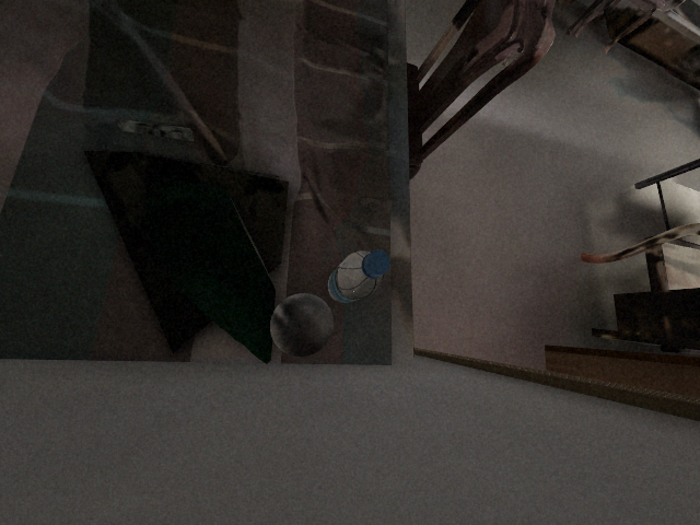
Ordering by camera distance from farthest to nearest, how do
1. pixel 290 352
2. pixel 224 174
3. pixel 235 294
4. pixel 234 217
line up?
pixel 224 174 > pixel 234 217 > pixel 235 294 > pixel 290 352

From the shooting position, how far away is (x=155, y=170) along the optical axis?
0.48 metres

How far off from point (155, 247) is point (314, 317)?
10.75 inches

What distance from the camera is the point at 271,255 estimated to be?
1.617ft

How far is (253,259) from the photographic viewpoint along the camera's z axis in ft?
1.45

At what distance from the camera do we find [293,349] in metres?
0.39

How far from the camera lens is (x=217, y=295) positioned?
418 mm

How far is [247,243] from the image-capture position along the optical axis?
0.44 meters

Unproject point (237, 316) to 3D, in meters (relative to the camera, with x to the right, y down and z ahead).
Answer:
(-0.172, 0.083, 0.414)

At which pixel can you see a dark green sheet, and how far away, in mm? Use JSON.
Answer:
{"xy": [181, 231], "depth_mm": 437}

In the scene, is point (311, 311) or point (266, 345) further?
point (266, 345)

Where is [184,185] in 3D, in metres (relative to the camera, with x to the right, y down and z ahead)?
(-0.282, -0.131, 0.466)

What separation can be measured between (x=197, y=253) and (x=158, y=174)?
17.1 centimetres

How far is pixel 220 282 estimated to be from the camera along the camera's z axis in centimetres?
42.3

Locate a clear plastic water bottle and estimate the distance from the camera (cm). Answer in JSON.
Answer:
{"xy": [365, 281], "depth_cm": 34.4}

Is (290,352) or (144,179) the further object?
(144,179)

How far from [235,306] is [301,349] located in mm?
122

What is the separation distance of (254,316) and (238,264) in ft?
0.28

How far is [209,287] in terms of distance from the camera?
1.379ft
